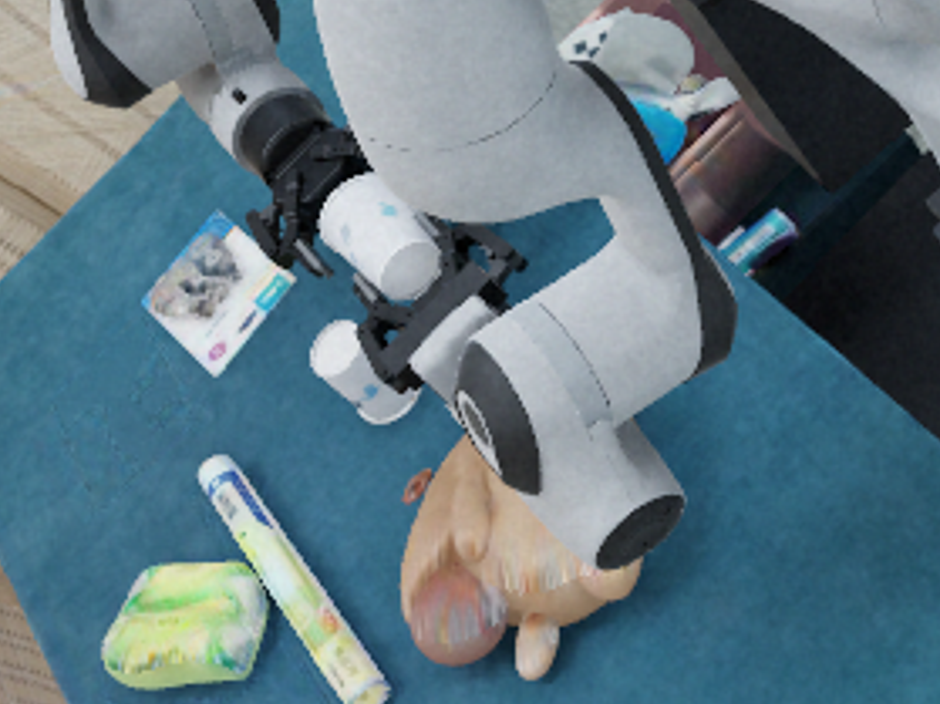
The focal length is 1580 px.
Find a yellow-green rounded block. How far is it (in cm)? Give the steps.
Pixel: (146, 645)
Endpoints: (183, 565), (183, 683)
Apparent size = 683 - 565 = 118 px
Actual size ≈ 10.1 cm
Distance from the camera = focal length * actual size / apparent size = 1580 * 10.1 / 118 = 135.2 cm
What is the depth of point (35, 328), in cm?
173.6
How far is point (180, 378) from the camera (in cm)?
158.5
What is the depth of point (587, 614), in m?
1.22
